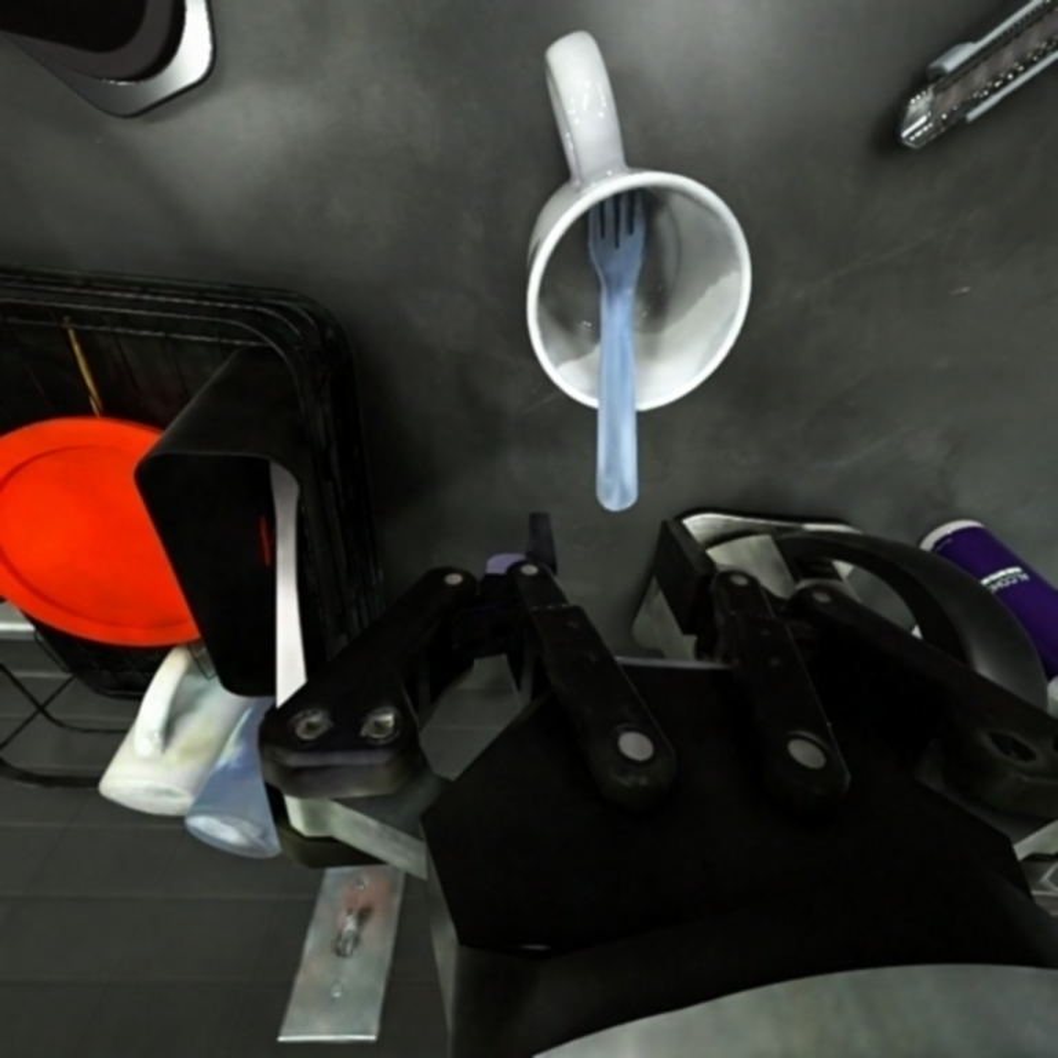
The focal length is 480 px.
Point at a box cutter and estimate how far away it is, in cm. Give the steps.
Pixel: (949, 92)
Endpoints: (957, 44), (998, 100)
Span in the image = √((998 − 957)² + (100 − 44)²) = 69 px
Physical span ≈ 3.1 cm
Depth = focal length × physical span / span in the image = 480 × 3.1 / 69 = 21.6 cm
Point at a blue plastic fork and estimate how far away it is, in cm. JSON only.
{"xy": [617, 397], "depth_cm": 21.4}
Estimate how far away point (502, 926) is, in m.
0.054
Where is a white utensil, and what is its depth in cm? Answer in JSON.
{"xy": [289, 670], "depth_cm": 25.0}
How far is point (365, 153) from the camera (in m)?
0.242
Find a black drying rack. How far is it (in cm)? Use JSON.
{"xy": [289, 357], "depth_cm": 18.1}
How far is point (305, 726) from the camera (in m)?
0.075
